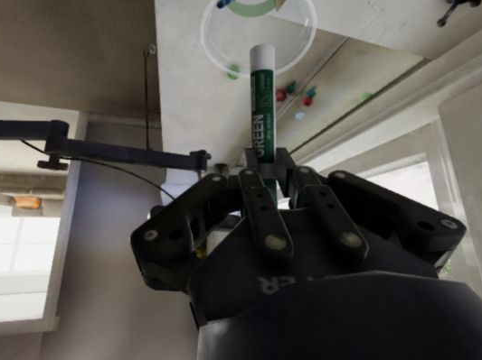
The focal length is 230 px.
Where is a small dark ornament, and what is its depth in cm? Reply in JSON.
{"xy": [456, 3], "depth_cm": 25.3}
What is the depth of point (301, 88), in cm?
74.9
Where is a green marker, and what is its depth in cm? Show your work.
Location: (264, 57)
Edges: (262, 44), (264, 178)
Size in the image = sqrt((264 - 262)**2 + (178 - 44)**2) = 134 px
Real size ~ 9.1 cm
Distance from the camera = focal length * real size / size in the image = 230 * 9.1 / 134 = 15.6 cm
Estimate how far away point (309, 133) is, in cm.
69.0
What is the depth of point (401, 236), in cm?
9.2
